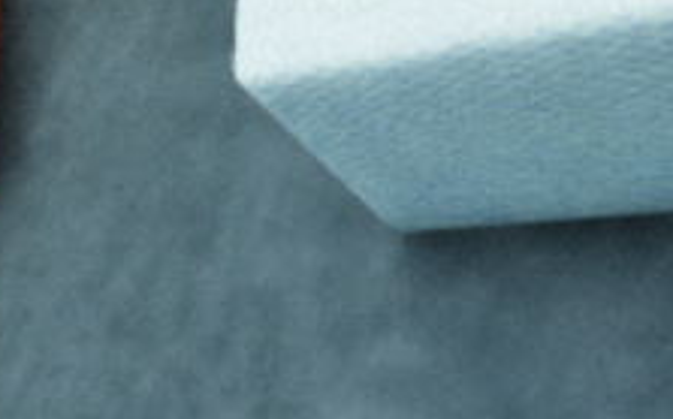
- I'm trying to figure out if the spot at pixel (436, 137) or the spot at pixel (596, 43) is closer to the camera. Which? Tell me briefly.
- Closer: the spot at pixel (596, 43)
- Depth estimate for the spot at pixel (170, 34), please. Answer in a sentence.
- The depth is 196 mm.
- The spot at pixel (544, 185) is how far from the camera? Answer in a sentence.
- The camera is 128 mm from the spot at pixel (544, 185).
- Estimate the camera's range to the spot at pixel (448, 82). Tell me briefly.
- About 96 mm.
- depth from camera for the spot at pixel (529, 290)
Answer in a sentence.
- The depth is 148 mm.
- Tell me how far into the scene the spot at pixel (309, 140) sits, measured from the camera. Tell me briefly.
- About 113 mm from the camera.
